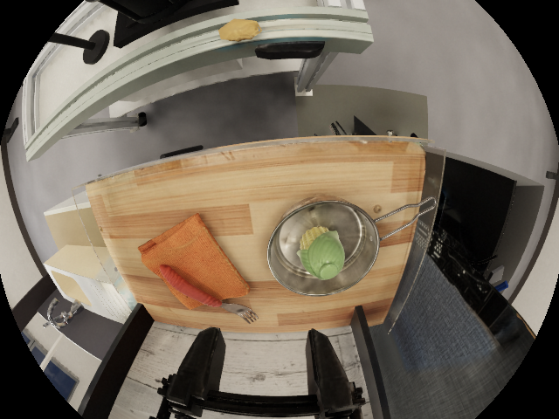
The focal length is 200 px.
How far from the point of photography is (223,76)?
0.403m

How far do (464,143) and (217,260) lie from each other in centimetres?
105.2

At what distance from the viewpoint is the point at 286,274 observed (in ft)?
0.588

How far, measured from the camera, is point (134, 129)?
1.771ft

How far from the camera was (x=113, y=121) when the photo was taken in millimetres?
422

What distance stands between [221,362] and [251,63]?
0.543 m

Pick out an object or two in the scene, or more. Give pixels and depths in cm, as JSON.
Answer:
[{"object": "silver metal pot", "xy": [362, 259], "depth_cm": 17.4}, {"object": "white furniture", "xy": [66, 207], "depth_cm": 25.9}, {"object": "fork", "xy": [240, 309], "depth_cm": 22.1}]

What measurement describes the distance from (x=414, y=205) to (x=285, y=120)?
556 millimetres

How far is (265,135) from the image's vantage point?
2.049 feet

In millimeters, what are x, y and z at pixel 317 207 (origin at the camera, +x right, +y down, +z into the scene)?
(33, -2, 168)

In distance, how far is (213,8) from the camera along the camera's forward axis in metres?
0.106

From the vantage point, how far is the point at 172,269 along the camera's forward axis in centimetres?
18.7

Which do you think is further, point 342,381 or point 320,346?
point 320,346

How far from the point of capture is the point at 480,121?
1.742ft

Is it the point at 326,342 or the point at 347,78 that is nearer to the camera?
the point at 326,342

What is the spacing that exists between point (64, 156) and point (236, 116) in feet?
3.623

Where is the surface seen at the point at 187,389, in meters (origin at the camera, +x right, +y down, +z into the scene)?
(-0.040, 0.079, 0.054)

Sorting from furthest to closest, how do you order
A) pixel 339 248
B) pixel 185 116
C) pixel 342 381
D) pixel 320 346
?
pixel 185 116 → pixel 339 248 → pixel 320 346 → pixel 342 381
